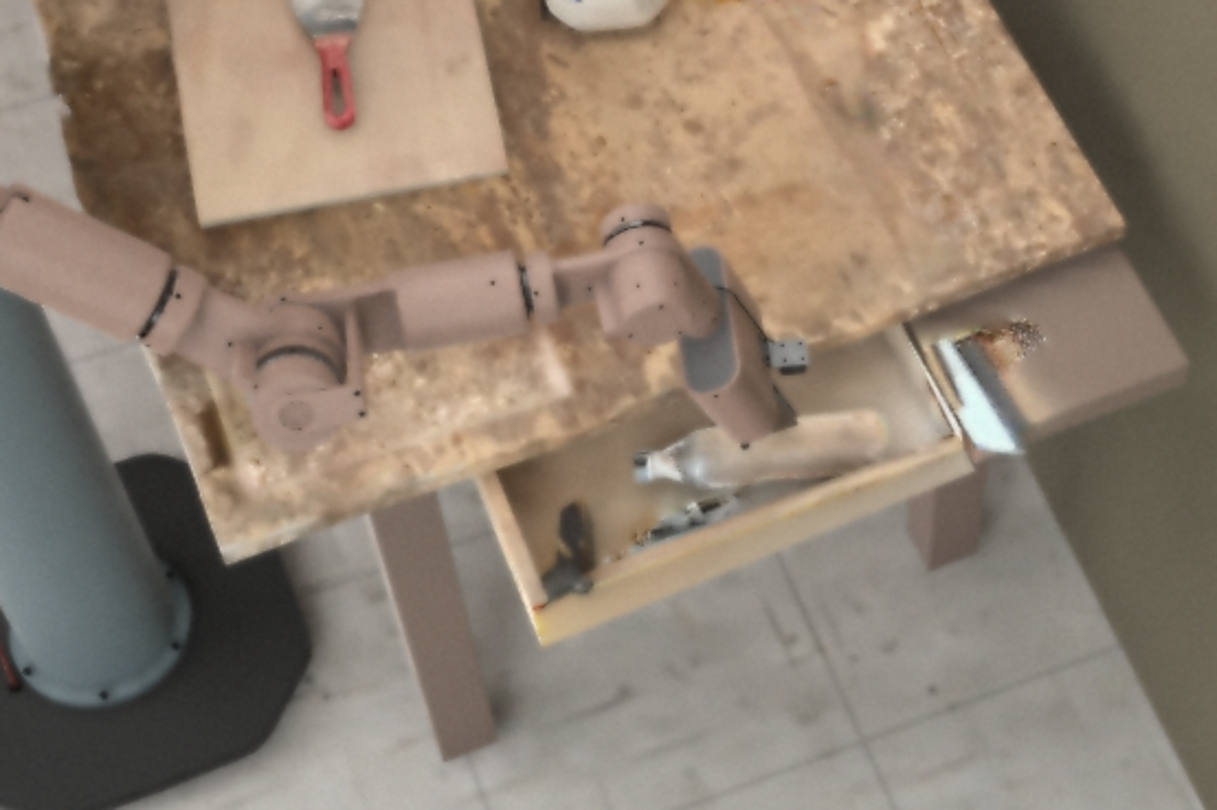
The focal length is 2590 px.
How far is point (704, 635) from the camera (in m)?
3.203
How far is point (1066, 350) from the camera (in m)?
2.437
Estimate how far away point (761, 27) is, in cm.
257.3
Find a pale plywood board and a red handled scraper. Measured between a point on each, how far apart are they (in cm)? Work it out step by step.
Pale plywood board: pixel (240, 55), depth ~ 250.7 cm
Red handled scraper: pixel (324, 9), depth ~ 253.4 cm
Difference across the image ~ 8.9 cm
Depth difference = 253.4 - 250.7 = 2.7 cm
Distance = sqrt(difference across the image**2 + depth difference**2) = sqrt(8.9**2 + 2.7**2) = 9.3 cm
